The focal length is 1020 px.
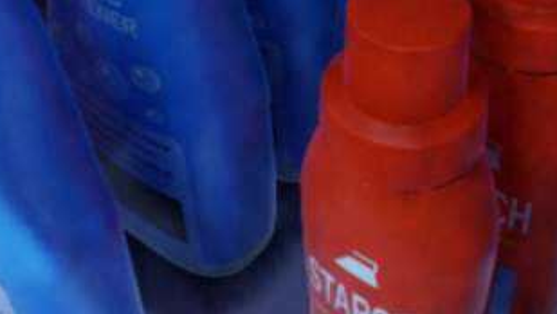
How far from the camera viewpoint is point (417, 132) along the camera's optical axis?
23.6cm

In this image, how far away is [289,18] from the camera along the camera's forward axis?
1.134 feet

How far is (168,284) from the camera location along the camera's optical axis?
386 mm

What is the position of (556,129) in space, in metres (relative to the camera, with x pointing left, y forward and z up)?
(-0.078, 0.282, 0.008)

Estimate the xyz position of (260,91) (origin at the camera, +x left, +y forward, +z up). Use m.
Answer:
(0.006, 0.329, 0.021)

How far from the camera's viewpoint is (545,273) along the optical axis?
0.333 meters

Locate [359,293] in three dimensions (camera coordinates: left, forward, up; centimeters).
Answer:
(-2.3, 28.5, -3.8)

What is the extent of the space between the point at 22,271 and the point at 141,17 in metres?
0.077

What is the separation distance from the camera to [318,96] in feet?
1.222

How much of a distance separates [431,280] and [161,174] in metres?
0.114

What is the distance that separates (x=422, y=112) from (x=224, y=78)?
0.315ft

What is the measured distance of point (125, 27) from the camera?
0.302 m

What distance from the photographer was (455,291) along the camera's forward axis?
0.269m

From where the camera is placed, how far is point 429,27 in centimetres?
22.5

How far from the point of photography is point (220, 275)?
1.249 ft

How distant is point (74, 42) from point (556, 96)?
15.1 centimetres
